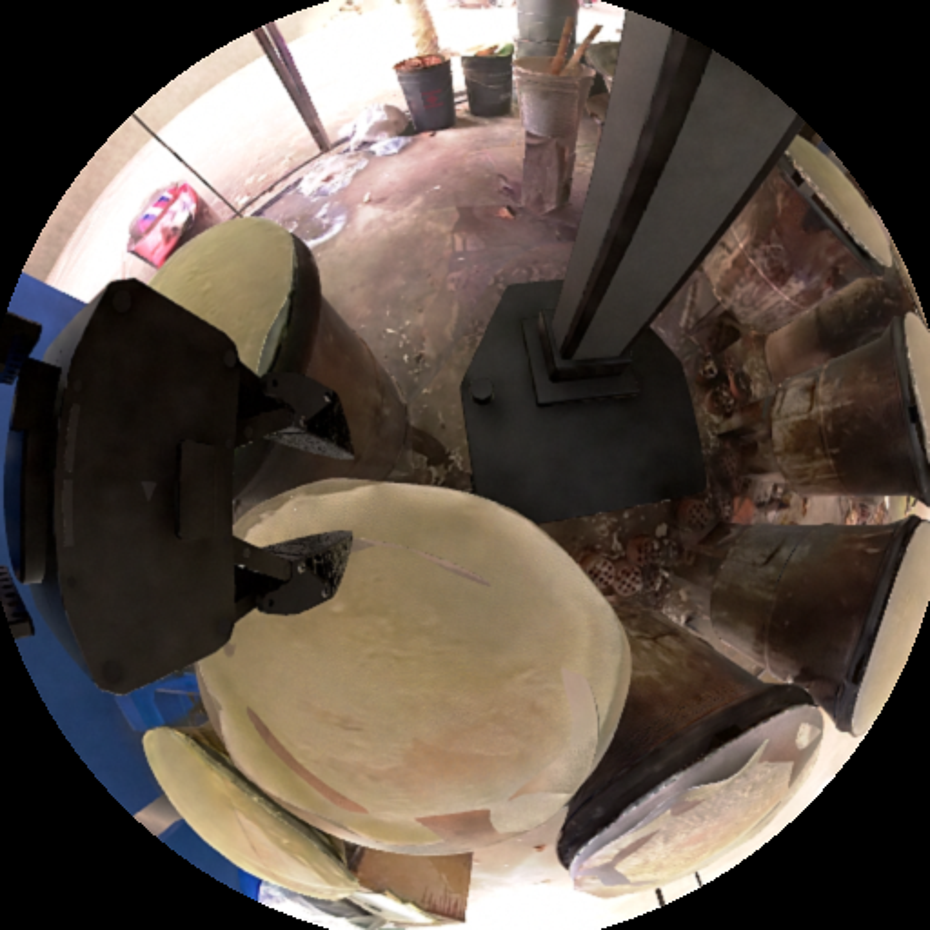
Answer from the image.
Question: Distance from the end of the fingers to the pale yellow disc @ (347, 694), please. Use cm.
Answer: 16.0

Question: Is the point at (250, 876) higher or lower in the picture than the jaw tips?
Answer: lower

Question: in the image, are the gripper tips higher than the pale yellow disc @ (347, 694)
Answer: yes

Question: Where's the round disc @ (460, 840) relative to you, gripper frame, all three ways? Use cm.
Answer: 6.6 right, 37.0 down and 2.8 forward

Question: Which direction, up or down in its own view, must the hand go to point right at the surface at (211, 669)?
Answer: down

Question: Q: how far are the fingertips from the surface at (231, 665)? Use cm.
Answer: 21.9

